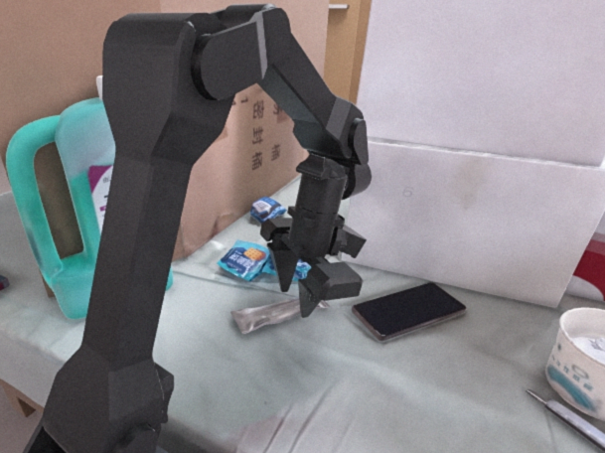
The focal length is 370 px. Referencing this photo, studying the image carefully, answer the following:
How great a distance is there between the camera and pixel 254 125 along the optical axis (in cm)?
79.1

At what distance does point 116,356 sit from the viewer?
0.773ft

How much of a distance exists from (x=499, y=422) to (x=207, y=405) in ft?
1.056

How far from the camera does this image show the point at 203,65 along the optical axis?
20.5 cm

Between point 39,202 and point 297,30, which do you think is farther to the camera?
point 297,30

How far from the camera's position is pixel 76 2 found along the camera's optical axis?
42.4 centimetres

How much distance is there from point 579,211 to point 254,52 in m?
0.522

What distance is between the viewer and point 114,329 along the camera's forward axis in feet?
0.769

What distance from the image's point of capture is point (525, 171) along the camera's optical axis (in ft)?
1.801

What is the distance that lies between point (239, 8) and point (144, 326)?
0.242 m

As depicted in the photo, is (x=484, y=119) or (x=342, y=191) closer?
(x=342, y=191)

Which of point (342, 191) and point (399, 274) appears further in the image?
point (399, 274)

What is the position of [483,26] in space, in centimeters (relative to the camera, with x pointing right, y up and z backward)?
(22.8, 25.4, -50.4)

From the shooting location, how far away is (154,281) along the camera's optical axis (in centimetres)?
24.7

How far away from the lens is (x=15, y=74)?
0.413 meters

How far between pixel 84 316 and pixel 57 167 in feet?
0.688

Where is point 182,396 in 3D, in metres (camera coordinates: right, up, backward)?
(-0.138, -0.195, -0.409)
